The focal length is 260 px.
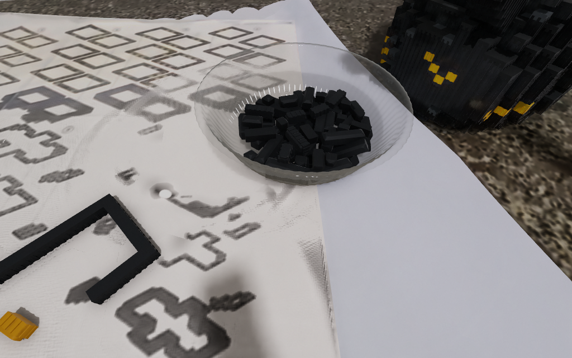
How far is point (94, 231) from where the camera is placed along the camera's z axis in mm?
162

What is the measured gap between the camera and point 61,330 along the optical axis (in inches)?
5.09

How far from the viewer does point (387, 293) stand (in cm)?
14.1

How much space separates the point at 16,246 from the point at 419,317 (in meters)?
0.235

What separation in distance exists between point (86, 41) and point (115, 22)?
4.6cm

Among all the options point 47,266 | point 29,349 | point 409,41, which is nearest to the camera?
point 29,349

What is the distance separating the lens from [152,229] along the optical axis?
163mm

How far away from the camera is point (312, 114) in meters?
0.202

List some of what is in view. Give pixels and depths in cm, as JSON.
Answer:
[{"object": "black brick", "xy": [319, 165], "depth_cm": 16.5}, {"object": "yellow brick", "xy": [19, 331], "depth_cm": 12.2}]

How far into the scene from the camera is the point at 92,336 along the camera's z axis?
128 mm

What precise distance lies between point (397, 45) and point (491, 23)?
7.9 cm

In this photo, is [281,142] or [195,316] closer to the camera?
[195,316]

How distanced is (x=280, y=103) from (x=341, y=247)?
0.119m

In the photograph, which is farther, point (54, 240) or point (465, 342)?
point (54, 240)

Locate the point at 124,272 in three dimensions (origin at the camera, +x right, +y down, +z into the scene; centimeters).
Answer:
(-8.7, 5.0, 13.9)

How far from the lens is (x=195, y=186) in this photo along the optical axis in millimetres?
183

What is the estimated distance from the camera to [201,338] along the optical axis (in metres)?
0.127

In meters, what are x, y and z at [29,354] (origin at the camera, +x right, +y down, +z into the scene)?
(-0.122, 0.083, 0.123)
